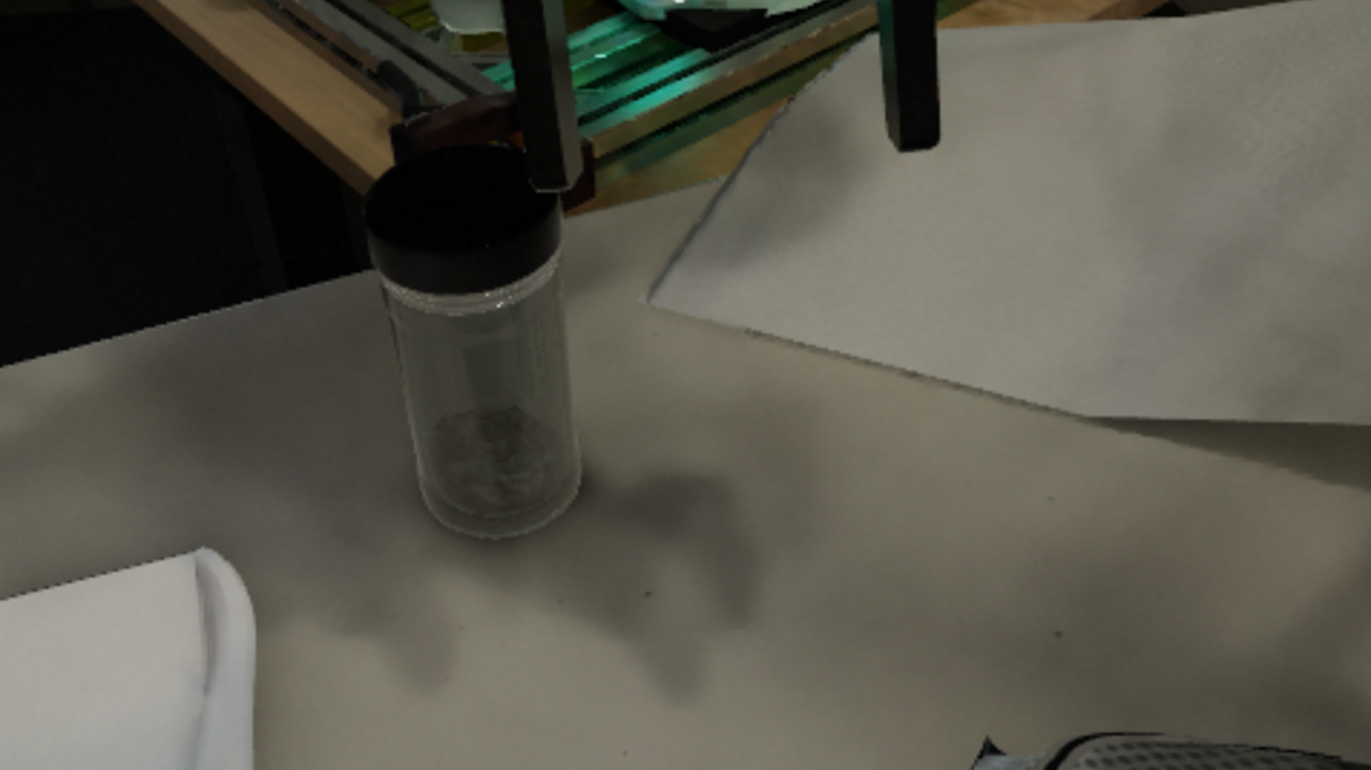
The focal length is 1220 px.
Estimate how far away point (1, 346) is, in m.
1.87
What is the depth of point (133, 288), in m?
1.96
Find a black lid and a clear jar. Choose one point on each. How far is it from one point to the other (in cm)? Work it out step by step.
Black lid: pixel (501, 222), depth ≈ 29.4 cm
Clear jar: pixel (521, 412), depth ≈ 32.1 cm
Offset across the image ≈ 4.9 cm
Depth offset = 32.1 - 29.4 = 2.7 cm
Straight-line distance = sqrt(offset across the image^2 + depth offset^2) = sqrt(4.9^2 + 2.7^2) = 5.6 cm
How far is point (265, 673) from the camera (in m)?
0.32
